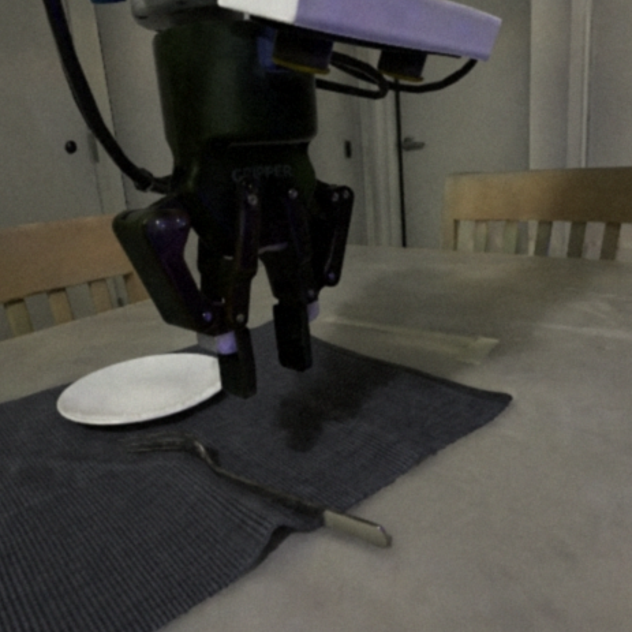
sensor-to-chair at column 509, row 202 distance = 1036 mm
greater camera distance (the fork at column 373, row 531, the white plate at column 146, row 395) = The white plate
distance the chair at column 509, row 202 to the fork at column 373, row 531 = 902 mm
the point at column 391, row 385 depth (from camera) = 457 mm
